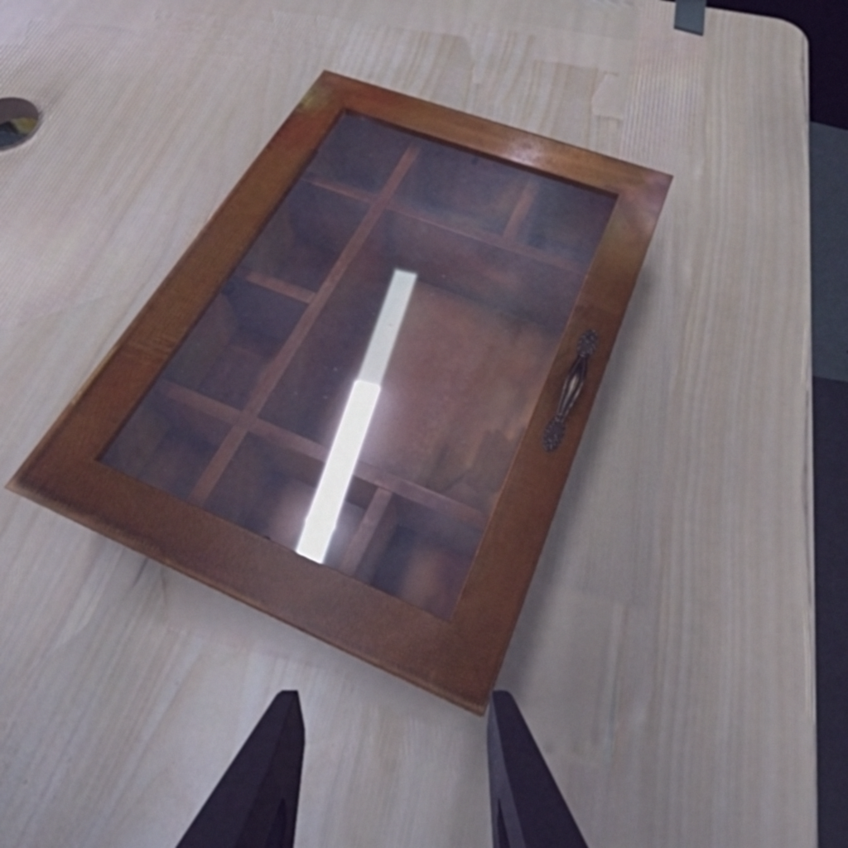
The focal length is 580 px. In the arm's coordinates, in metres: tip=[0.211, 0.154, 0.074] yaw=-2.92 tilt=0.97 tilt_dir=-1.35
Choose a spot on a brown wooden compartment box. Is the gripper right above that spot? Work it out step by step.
Brown wooden compartment box: at (396, 508)
Where the gripper would land: (410, 696)
Error right in the picture ≈ -0.005 m
Error up in the picture ≈ 0.065 m
Picture right, in the arm's axes = (cos(yaw), sin(yaw)) = (cos(-2.92), sin(-2.92)) = (-0.976, -0.220)
Picture up, in the arm's axes = (-sin(yaw), cos(yaw)) = (0.220, -0.976)
Move = error right × picture right + error up × picture up = -0.005 × (-0.976, -0.220) + 0.065 × (0.220, -0.976) = (0.019, -0.062) m
Target = tip + move = (0.211, 0.154) + (0.019, -0.062) = (0.230, 0.092) m
Distance to move = √(0.019² + (-0.062)²) = 0.065 m
Lined up (within 0.02 m)? 0.065 ≥ 0.02, so no
